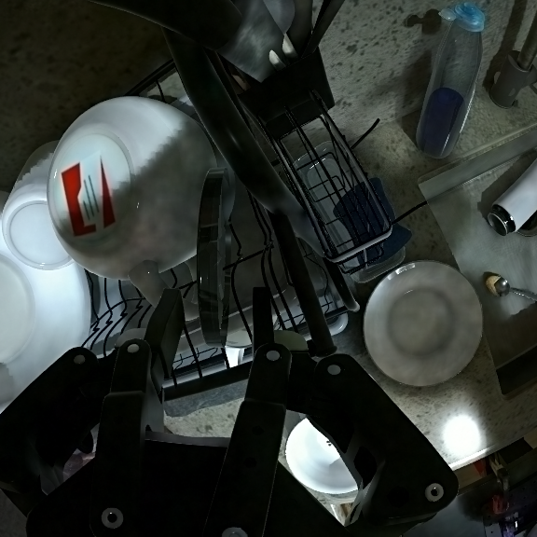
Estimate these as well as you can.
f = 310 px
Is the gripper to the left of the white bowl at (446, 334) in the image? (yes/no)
yes
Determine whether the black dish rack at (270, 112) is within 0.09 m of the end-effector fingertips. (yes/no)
no
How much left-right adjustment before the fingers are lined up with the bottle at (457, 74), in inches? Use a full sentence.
The lateral shift required before the jaws line up with the bottle at (457, 74) is 9.3 in right.
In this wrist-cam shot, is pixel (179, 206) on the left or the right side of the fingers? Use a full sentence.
With the gripper as reference, pixel (179, 206) sits to the left.
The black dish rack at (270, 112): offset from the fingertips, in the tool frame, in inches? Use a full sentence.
In the gripper's frame, the offset from the fingertips to the black dish rack at (270, 112) is 1.1 in right, 3.1 in up and 4.8 in forward.
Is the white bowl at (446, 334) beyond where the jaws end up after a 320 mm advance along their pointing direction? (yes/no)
no
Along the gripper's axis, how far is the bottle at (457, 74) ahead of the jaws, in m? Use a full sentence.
The bottle at (457, 74) lies ahead of the gripper tips, along the gripper axis, by 0.202 m.
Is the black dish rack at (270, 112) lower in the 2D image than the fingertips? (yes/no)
No.
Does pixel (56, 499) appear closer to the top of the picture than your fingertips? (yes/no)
No.
